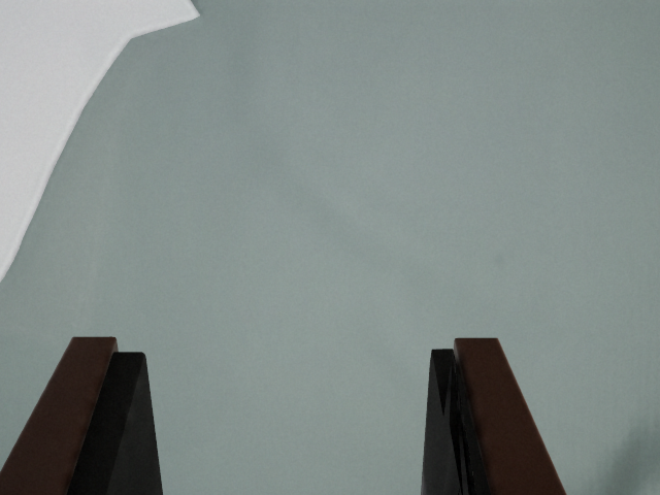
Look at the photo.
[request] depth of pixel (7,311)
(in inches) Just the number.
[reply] 11
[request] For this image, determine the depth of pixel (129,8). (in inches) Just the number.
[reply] 9
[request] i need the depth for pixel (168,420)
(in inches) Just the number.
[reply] 11
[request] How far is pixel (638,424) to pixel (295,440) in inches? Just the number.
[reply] 4
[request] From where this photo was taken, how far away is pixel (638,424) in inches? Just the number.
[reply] 10
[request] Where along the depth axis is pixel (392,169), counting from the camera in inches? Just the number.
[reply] 10
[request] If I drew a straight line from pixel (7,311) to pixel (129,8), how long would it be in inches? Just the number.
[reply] 4
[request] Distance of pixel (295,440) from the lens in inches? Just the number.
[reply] 11
